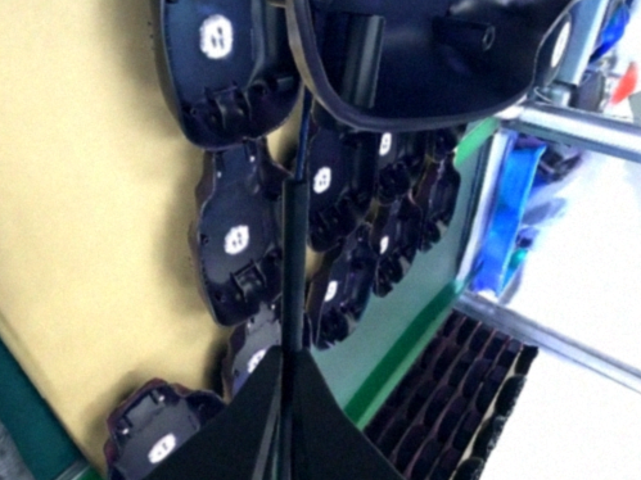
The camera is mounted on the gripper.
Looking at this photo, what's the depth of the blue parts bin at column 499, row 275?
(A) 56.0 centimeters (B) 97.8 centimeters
(B)
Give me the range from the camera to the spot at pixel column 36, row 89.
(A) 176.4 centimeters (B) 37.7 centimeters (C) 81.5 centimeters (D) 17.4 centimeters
(D)
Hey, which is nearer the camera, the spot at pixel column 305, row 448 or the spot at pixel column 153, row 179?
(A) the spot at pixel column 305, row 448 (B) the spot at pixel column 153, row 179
(A)
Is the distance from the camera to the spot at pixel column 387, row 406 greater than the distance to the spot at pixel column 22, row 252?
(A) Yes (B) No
(A)
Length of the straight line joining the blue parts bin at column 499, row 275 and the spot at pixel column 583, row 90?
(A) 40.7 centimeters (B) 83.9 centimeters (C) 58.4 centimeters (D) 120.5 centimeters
(A)
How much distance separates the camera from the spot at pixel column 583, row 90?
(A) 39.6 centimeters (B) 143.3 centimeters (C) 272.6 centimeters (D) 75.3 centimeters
(D)
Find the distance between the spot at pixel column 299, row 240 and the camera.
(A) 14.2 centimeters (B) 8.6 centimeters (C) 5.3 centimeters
(B)
